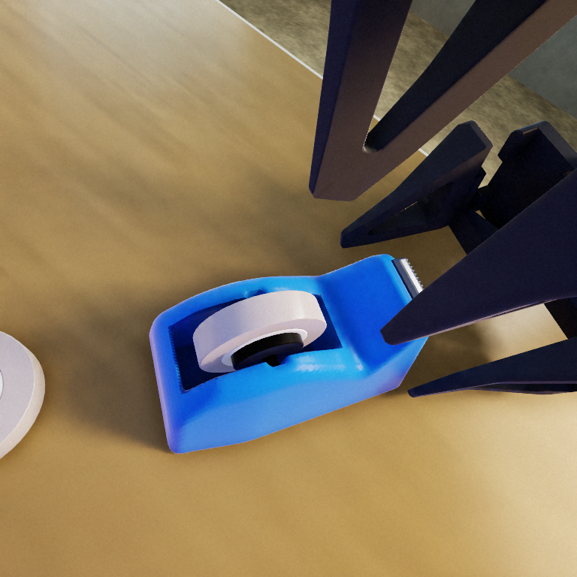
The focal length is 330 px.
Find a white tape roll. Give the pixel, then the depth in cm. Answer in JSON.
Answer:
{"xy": [215, 348], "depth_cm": 9.7}

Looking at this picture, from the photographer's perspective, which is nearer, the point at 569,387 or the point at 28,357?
the point at 28,357

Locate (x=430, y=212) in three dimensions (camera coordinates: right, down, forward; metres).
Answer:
(0.084, -0.045, 0.196)

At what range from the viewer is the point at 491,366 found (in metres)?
0.130

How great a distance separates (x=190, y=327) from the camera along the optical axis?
11.8 cm

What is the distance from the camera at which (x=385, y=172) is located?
0.082 meters

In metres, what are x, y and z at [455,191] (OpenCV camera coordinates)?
(0.088, -0.051, 0.174)

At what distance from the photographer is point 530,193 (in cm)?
16.8

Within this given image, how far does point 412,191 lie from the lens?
160 mm

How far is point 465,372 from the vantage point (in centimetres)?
13.3

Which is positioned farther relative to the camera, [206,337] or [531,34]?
[206,337]

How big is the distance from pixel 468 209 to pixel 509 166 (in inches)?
1.11

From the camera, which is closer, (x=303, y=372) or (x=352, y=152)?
(x=352, y=152)

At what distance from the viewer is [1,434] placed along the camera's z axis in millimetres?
104

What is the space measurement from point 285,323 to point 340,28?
0.069 m

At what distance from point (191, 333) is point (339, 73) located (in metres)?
0.097

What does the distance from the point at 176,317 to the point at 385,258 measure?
0.264ft

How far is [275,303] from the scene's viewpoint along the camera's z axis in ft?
0.320
